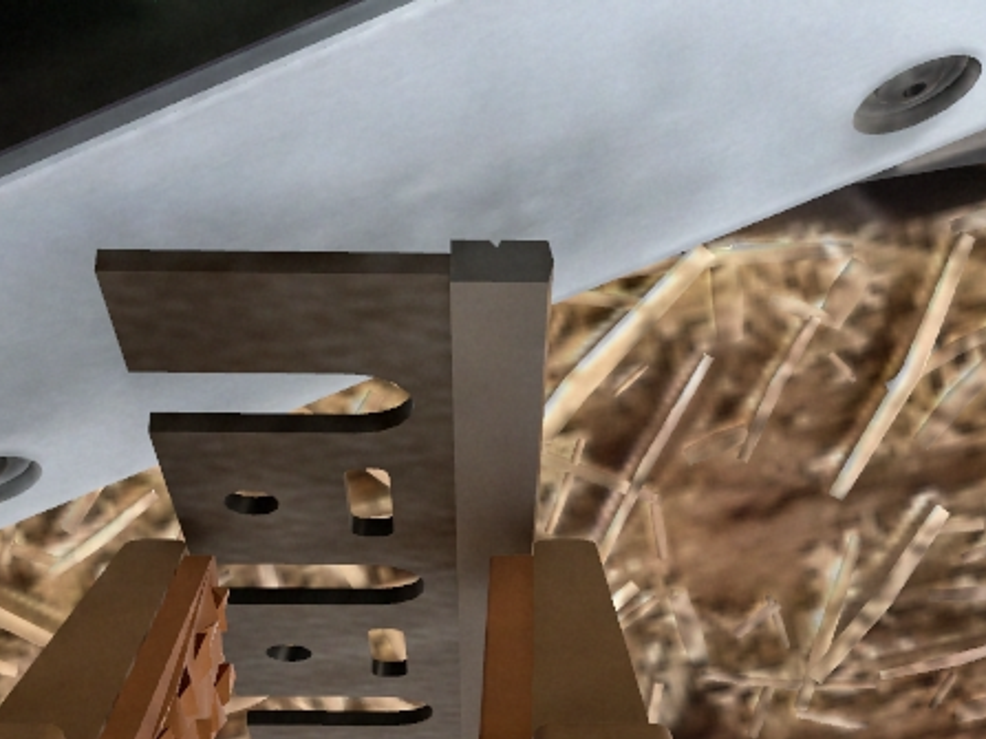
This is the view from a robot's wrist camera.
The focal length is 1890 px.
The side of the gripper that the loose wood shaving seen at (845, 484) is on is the right.
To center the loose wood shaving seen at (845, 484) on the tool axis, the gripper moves 61 millimeters to the right and 47 millimeters down.
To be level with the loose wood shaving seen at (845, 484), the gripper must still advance 161 millimeters.
